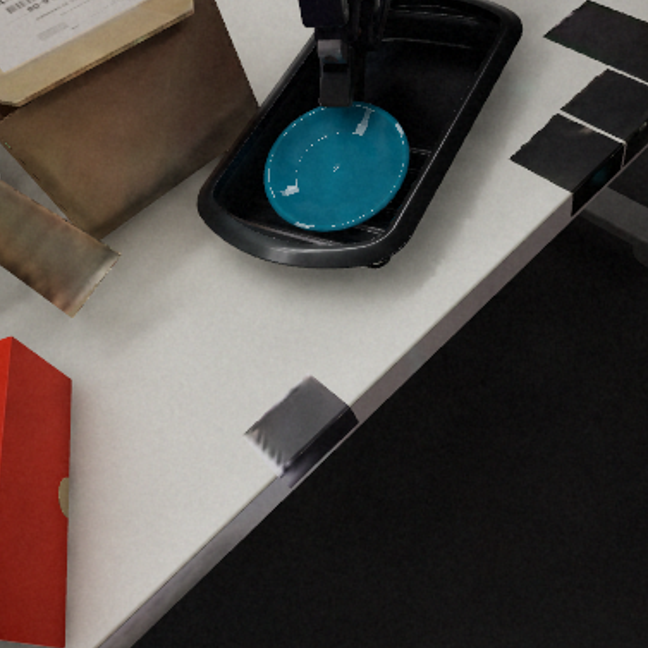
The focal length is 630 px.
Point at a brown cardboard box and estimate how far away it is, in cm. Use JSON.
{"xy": [69, 47], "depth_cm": 37.1}
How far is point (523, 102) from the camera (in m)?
0.432
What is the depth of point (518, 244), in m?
0.376
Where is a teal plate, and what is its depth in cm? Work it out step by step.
Position in the image: (327, 176)
Endpoints: (283, 219), (389, 113)
Apparent size = sqrt((389 - 283)^2 + (219 - 113)^2) = 150 px
True size: about 10.0 cm
Depth = focal length * true size / apparent size = 630 * 10.0 / 150 = 42.0 cm
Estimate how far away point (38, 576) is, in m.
0.314
